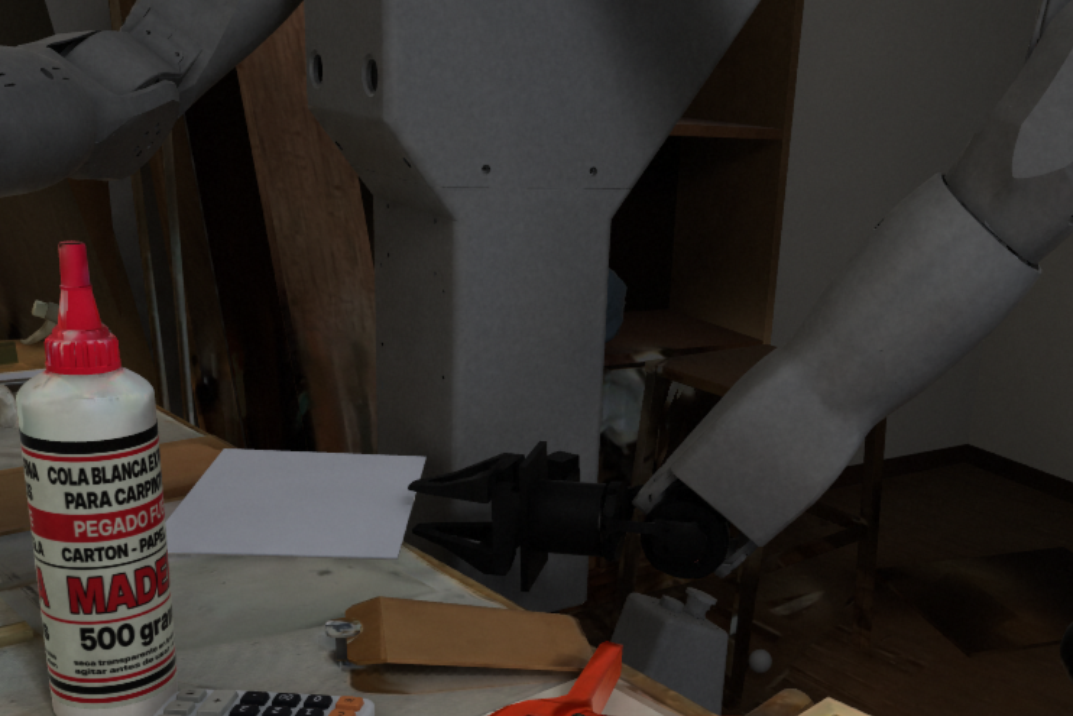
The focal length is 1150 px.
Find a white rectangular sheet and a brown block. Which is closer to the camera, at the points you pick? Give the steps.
White rectangular sheet: at (220, 517), depth ~ 87.2 cm
Brown block: at (470, 631), depth ~ 70.6 cm
Depths: 70.6 < 87.2
Answer: brown block
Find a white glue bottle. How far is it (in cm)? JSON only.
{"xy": [106, 531], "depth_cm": 56.5}
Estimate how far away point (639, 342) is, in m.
2.744
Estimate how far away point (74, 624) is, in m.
0.576
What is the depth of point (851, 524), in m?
2.636
